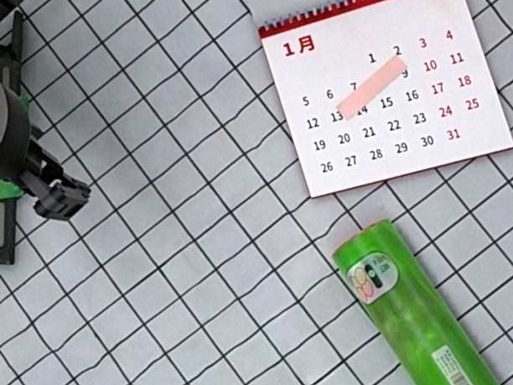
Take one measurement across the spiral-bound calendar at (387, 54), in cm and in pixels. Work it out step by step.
Real size ≈ 20.3 cm
Opposite edges: (277, 91), (474, 26)
Apparent size = √((474 - 277)² + (91 - 26)²) = 207 px
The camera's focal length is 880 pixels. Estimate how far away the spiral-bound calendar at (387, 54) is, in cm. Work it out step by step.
Distance = focal length · real size / apparent size = 880 · 20.3 / 207 = 86.3 cm
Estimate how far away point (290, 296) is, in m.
0.867
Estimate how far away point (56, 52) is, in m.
0.916
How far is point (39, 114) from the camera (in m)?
0.914
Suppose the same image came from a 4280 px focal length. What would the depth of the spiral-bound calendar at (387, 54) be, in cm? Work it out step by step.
Distance = focal length · real size / apparent size = 4280 · 20.3 / 207 = 419.7 cm
